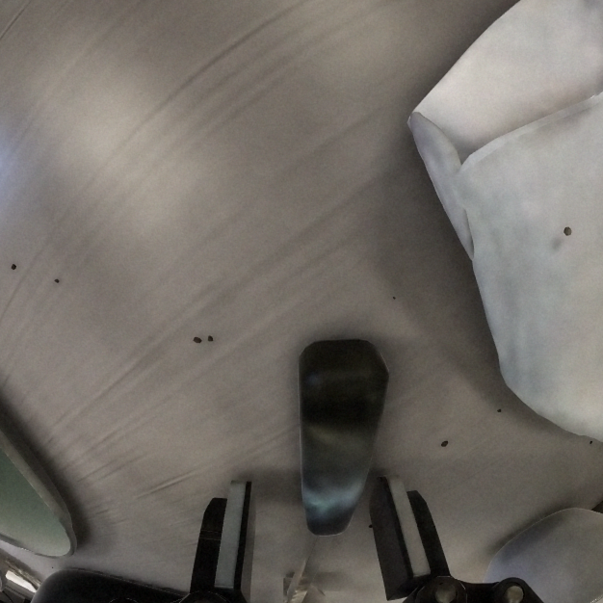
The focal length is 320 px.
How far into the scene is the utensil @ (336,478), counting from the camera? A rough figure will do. Roughly 7 cm from the viewpoint.
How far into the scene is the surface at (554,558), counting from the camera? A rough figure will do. Roughly 10 cm from the viewpoint.
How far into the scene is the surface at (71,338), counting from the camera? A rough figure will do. Roughly 7 cm from the viewpoint.
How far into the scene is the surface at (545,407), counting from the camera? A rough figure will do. Roughly 7 cm from the viewpoint.
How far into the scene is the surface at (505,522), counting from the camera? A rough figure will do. Roughly 13 cm from the viewpoint.
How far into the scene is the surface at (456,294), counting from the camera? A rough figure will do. Roughly 7 cm from the viewpoint.
